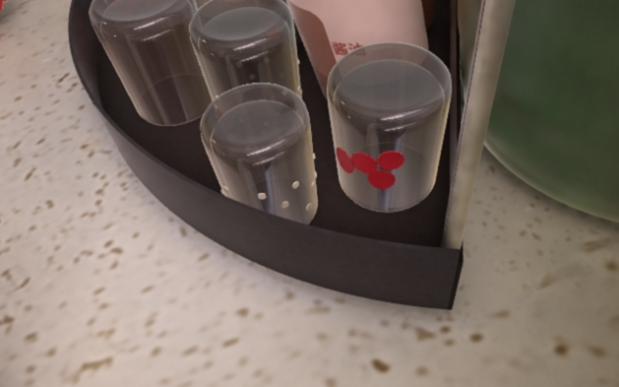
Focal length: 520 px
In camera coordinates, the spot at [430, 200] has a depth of ten inches.
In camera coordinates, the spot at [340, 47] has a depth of ten inches.
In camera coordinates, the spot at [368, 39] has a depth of ten inches.
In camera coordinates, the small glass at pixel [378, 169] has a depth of nine inches.
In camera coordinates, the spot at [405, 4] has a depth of ten inches.
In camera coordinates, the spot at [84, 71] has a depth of thirteen inches.
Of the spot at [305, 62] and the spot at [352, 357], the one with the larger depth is the spot at [305, 62].
